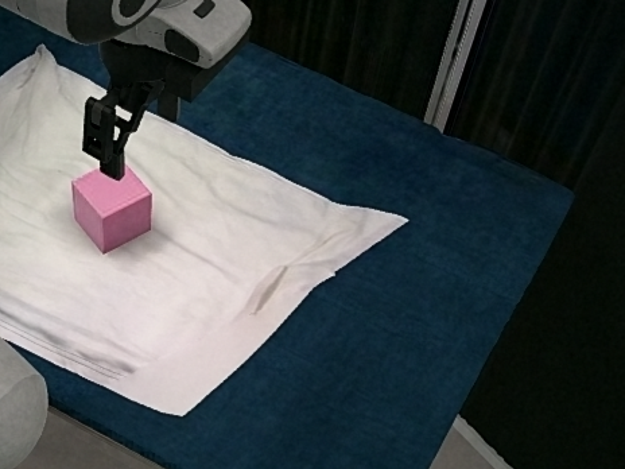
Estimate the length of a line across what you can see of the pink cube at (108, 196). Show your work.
Actual size ~ 9.5 cm
Edge pixels: (94, 169), (130, 239)
Size in pixels = sqrt((130 - 94)**2 + (239 - 169)**2) = 79 px
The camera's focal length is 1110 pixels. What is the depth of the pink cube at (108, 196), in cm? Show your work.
Depth = focal length * actual size / size in pixels = 1110 * 9.5 / 79 = 133.5 cm
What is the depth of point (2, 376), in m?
0.790
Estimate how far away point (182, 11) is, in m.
0.865
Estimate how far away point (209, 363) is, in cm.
125.9
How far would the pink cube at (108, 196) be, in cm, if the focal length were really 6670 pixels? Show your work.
Depth = focal length * actual size / size in pixels = 6670 * 9.5 / 79 = 802.1 cm
